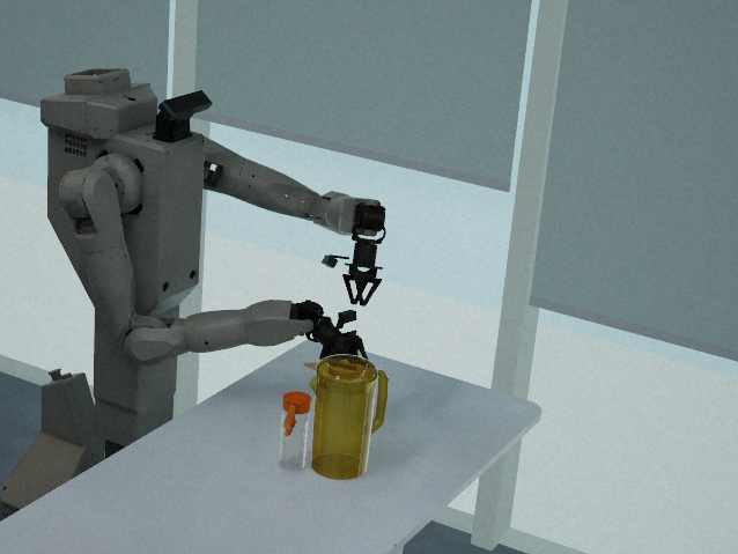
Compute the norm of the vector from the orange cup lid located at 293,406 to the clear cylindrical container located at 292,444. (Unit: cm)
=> 10 centimeters
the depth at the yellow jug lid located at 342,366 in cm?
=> 352 centimeters
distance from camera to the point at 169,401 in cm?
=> 413 centimeters
